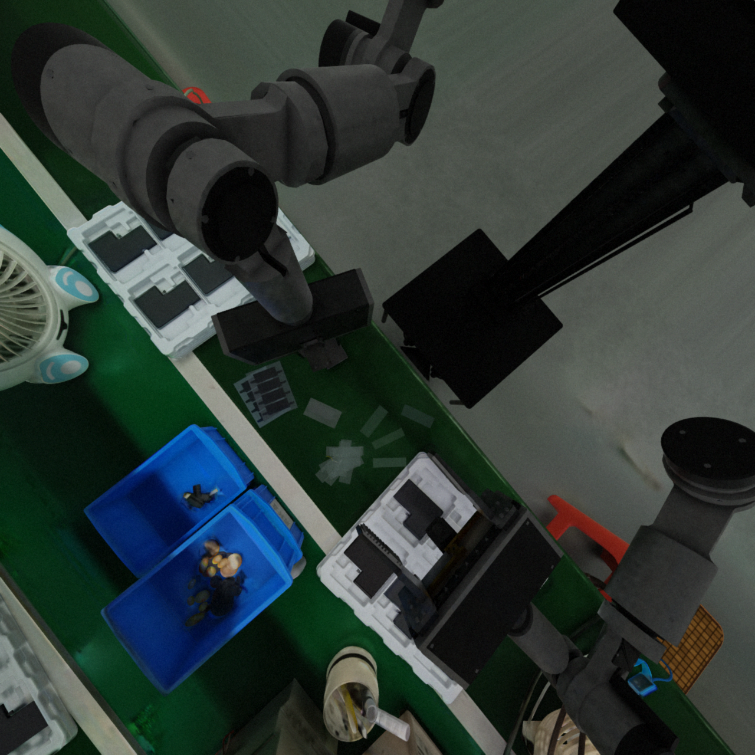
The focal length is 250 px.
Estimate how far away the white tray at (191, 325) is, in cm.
44.2
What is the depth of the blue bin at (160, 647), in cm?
31.7
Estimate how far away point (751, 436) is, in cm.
22.8
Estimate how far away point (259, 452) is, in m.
0.46
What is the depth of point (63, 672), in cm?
40.9
